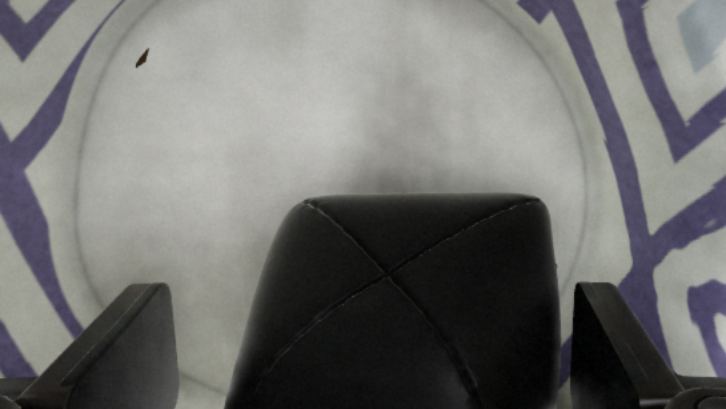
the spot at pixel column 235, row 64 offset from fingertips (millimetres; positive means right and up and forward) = -27, +43, +19
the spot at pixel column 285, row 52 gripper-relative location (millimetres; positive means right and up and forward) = -17, +45, +19
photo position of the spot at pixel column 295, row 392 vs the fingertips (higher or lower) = lower
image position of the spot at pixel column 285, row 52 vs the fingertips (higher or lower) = higher
